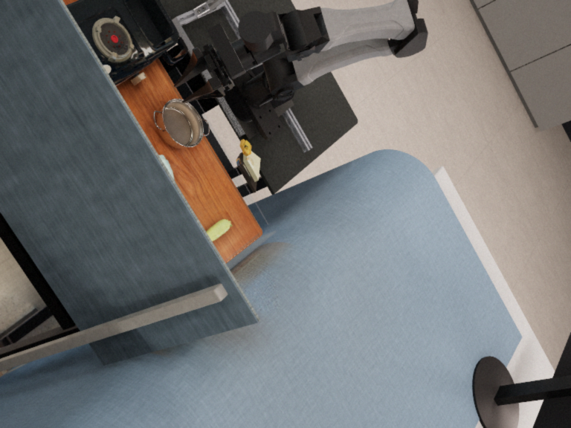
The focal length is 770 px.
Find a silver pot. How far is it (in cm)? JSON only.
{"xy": [183, 117], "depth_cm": 152.4}
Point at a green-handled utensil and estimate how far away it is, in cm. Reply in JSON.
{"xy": [224, 226], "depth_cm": 150.2}
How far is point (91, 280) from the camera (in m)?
1.254
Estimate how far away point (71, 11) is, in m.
1.343
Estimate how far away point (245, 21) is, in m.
1.300
